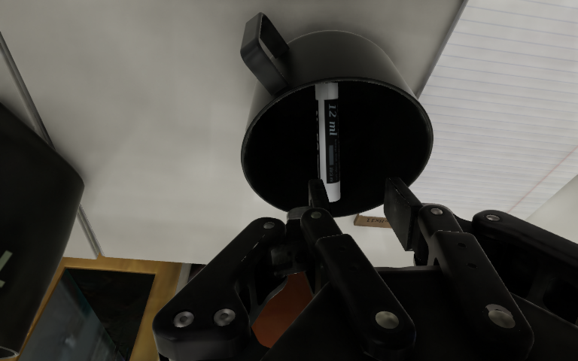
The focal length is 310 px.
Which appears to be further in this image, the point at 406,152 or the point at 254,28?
the point at 406,152

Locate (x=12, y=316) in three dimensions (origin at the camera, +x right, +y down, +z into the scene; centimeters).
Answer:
(-20.3, 10.0, 23.0)

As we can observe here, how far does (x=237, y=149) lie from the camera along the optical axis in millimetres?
315

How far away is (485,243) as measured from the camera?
0.114m

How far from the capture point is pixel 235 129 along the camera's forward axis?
29.7 centimetres

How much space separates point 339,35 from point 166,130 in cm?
18.1

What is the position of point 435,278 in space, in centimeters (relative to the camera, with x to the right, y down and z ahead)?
(4.2, 2.8, 9.0)

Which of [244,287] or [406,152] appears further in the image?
[406,152]

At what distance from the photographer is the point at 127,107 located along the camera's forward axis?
10.91 inches

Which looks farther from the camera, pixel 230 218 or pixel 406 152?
pixel 230 218

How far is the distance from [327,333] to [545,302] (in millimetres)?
79

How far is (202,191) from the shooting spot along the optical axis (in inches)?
14.16

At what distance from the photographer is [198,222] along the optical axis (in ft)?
1.323

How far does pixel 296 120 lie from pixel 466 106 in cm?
15.0

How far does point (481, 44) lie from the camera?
23.6 cm

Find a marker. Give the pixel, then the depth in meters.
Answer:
(323, 100), 0.229 meters

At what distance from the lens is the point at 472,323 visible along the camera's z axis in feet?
0.224

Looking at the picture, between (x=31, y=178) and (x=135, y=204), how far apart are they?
0.114 m
